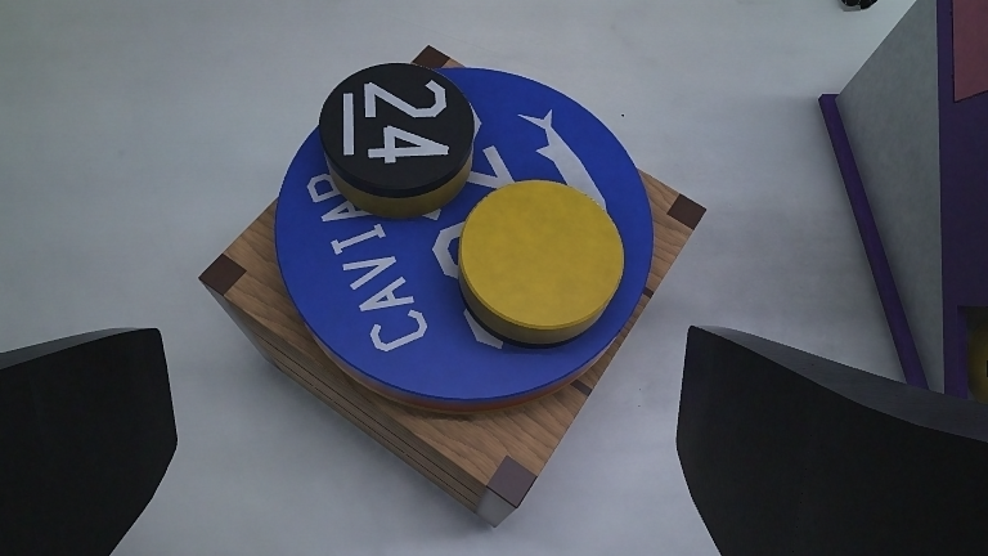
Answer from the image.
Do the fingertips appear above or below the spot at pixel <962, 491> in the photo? In the photo, the fingertips are above the spot at pixel <962, 491>.
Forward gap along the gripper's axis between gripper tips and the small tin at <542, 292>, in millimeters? 93 mm more.
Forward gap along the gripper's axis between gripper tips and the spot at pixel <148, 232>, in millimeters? 243 mm more.
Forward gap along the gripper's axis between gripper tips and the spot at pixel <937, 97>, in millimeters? 239 mm more.
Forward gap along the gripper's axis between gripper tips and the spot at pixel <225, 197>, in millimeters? 259 mm more.
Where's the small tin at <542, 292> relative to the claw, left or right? That's right.
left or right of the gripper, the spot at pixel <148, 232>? Left.
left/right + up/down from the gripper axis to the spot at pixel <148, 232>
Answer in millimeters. To line the gripper up with the spot at pixel <148, 232> in its own frame, it should move 168 mm left and 26 mm down.
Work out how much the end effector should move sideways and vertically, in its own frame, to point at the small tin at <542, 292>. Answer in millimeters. The gripper should go 24 mm right and 13 mm down.
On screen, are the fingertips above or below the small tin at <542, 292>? In the photo, the fingertips are below the small tin at <542, 292>.
